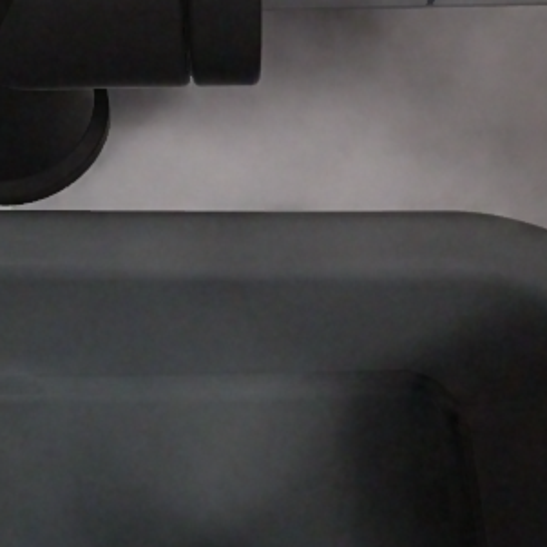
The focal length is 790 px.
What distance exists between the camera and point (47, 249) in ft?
0.447

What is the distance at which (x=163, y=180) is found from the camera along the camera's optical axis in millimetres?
147

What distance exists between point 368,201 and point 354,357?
0.050 meters

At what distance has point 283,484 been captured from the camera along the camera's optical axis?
192 millimetres

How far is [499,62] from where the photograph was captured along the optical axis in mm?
159

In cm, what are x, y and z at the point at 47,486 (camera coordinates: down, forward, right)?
(4.9, 19.0, -5.3)

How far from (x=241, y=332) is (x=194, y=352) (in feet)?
0.058

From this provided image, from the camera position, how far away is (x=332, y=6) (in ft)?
0.530

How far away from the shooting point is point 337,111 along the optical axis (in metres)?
0.154

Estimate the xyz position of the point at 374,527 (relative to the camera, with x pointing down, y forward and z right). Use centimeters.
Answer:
(5.7, 19.0, 2.2)

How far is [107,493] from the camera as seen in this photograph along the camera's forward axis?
19.0 centimetres

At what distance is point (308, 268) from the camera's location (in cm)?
13.8

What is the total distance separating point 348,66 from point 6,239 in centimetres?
7.5

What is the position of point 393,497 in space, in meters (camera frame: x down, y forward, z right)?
(0.050, 0.192, 0.027)

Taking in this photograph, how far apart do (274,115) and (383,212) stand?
0.030 meters

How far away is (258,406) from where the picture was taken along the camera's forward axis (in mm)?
198

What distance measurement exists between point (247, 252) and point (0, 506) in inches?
3.79
